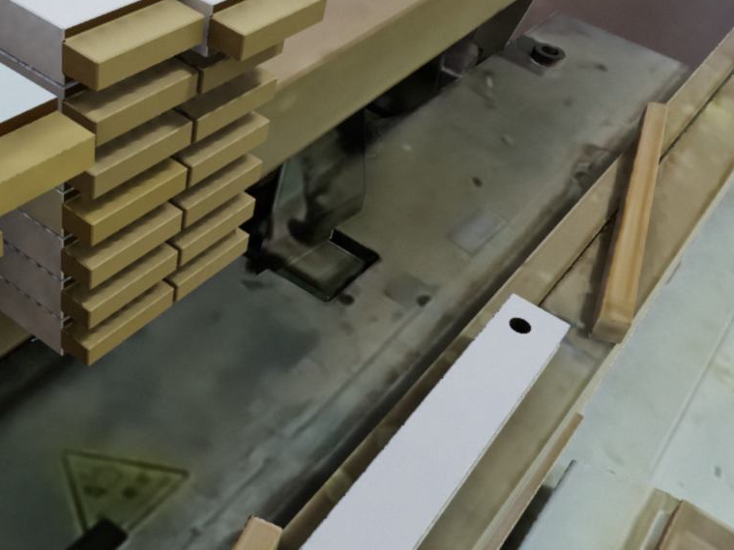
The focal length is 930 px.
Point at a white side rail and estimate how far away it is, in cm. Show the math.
Pixel: (506, 374)
Edges: (409, 416), (473, 469)
Size in pixels = √((473 − 409)² + (469 − 416)²) = 83 px
Physical size ≈ 2.6 cm
Distance = focal length × physical size ÷ size in pixels = 930 × 2.6 ÷ 83 = 29.1 cm
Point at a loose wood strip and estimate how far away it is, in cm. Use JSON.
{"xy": [620, 295], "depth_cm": 36.5}
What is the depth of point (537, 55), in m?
0.611
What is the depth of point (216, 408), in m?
0.353
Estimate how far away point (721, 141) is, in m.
0.497
